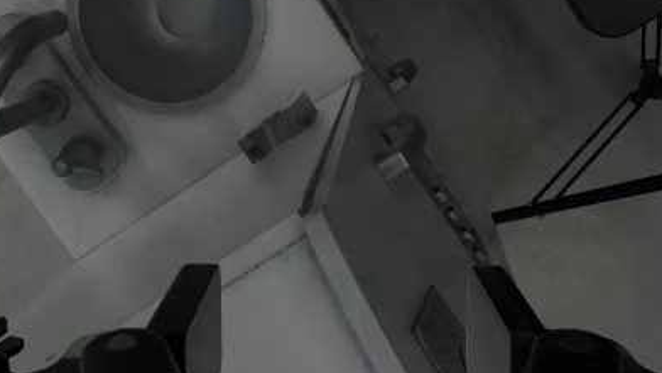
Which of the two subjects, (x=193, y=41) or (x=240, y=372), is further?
(x=193, y=41)

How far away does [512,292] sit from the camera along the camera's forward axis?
14.8 centimetres

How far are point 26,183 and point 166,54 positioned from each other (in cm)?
16.3

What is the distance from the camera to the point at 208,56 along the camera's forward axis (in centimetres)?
74.6

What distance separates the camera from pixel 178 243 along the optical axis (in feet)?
1.47

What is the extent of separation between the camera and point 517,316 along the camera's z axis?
137 mm

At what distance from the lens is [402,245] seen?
0.42 metres

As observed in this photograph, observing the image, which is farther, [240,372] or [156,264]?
[156,264]

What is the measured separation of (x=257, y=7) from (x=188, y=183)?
160mm

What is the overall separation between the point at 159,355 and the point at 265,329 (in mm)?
225

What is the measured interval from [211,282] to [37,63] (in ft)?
1.95

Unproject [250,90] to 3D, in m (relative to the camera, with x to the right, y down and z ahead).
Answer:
(-0.066, -0.079, 0.702)

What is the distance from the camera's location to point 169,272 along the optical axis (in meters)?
0.38

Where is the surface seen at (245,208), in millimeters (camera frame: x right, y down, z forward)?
(-41, 10, 412)

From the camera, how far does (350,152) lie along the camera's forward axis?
43.7 cm

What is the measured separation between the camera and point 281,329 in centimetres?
33.9
